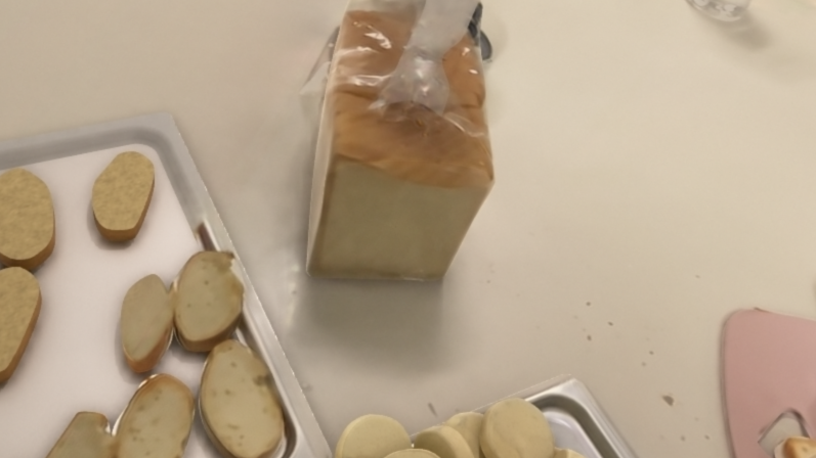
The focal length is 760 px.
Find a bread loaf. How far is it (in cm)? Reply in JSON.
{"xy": [416, 143], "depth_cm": 51.9}
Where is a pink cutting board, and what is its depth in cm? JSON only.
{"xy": [808, 355], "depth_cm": 61.5}
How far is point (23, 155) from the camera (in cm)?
62.8
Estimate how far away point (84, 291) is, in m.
0.557
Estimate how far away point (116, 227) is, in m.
0.581
